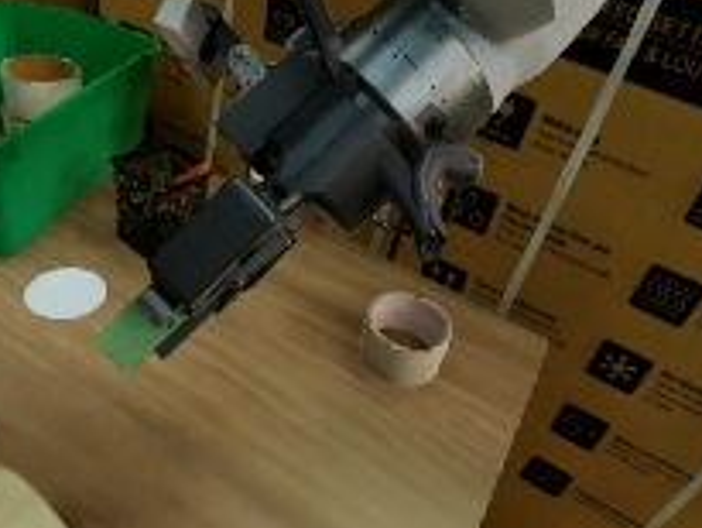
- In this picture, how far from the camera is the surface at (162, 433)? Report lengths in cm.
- approx. 51.0 cm
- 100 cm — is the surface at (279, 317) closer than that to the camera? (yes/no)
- yes
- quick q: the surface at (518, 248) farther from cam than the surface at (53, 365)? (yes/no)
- yes
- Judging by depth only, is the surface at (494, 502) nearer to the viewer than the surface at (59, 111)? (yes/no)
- no
